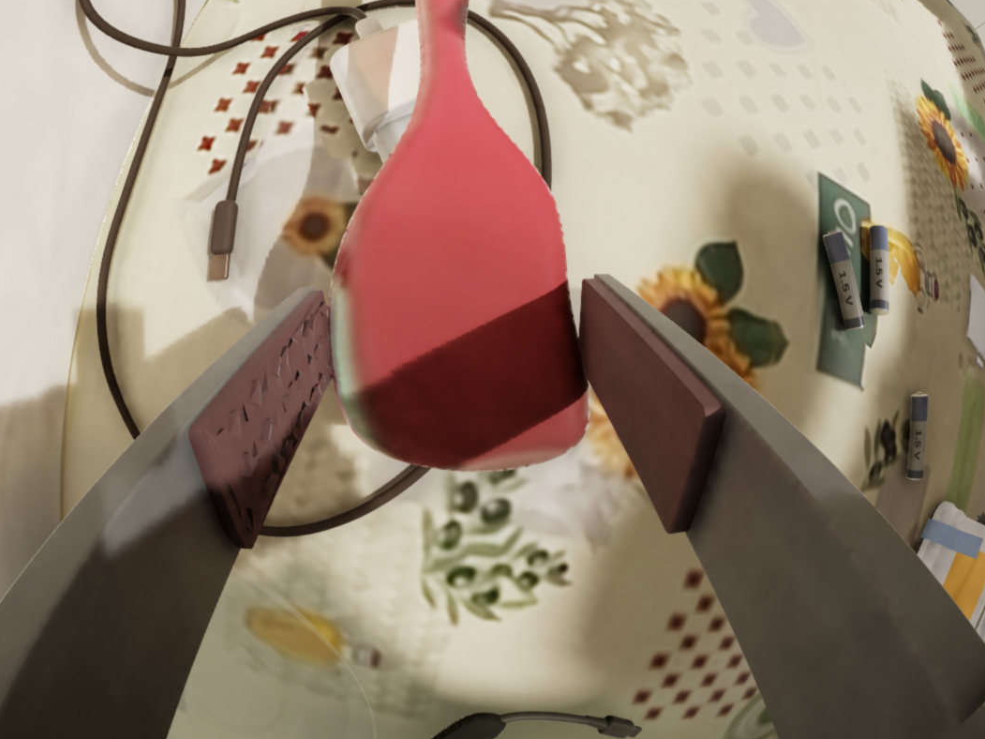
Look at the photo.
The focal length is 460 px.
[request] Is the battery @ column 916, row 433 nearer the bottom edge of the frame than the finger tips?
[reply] yes
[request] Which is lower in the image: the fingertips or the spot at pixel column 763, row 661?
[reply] the spot at pixel column 763, row 661
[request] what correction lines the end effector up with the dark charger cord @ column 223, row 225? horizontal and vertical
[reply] left 8 cm, then up 2 cm
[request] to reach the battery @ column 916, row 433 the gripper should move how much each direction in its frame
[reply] right 23 cm, then down 6 cm, then forward 2 cm
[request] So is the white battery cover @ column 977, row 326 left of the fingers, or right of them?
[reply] right
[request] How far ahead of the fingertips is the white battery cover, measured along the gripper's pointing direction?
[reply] about 5 cm
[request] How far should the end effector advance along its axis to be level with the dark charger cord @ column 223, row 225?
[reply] about 6 cm
